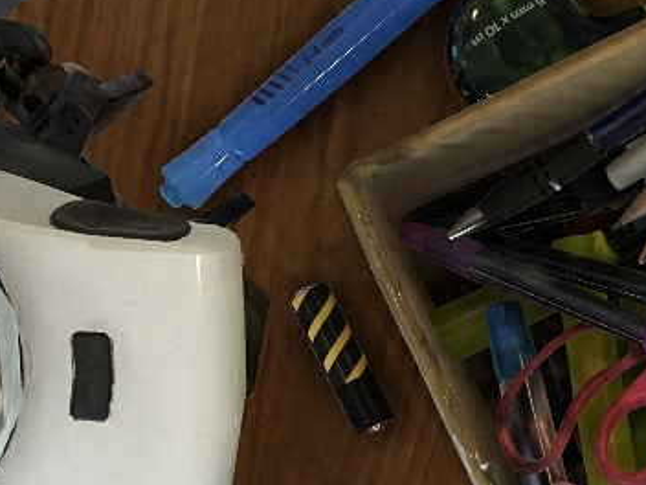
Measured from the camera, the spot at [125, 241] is 68 centimetres away.
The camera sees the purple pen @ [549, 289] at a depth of 88 centimetres.
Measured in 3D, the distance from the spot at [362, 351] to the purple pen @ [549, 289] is 9 centimetres.
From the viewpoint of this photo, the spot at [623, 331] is 87 centimetres away.
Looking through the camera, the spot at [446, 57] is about 93 centimetres away.
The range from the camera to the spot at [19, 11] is 97 centimetres.
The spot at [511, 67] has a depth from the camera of 92 centimetres.
